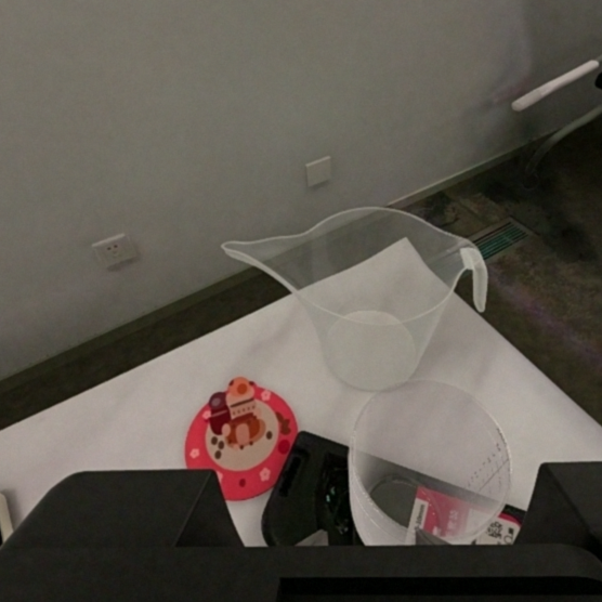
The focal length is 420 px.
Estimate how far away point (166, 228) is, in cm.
121.8
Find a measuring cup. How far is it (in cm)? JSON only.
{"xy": [436, 462], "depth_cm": 32.5}
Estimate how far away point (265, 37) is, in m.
1.033
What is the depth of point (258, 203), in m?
1.346
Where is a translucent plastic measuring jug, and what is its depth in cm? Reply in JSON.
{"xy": [365, 314], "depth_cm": 52.8}
